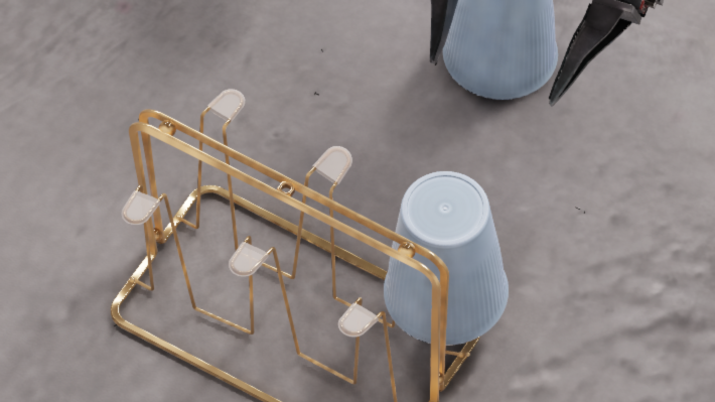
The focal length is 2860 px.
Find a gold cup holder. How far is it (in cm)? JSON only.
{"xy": [226, 107], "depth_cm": 189.2}
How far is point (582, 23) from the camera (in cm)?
187.5
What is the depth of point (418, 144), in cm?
205.9
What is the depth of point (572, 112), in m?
2.08
